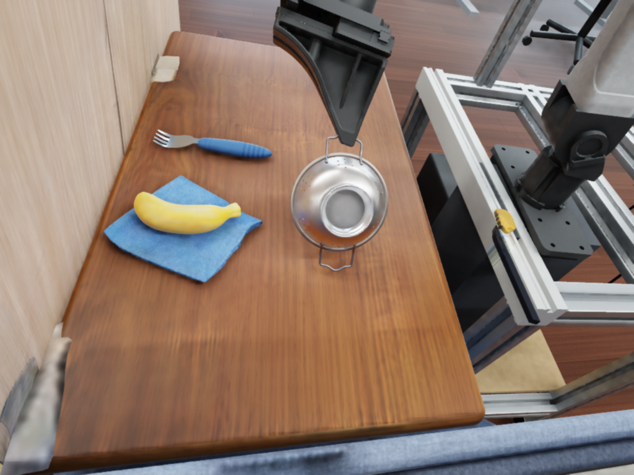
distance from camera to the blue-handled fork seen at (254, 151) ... 0.490 m
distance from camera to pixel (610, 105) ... 0.397 m
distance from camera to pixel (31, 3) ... 0.260 m
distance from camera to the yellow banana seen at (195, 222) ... 0.379 m
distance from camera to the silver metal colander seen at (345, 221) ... 0.365 m
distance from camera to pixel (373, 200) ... 0.365 m
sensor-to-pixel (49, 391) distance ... 0.294 m
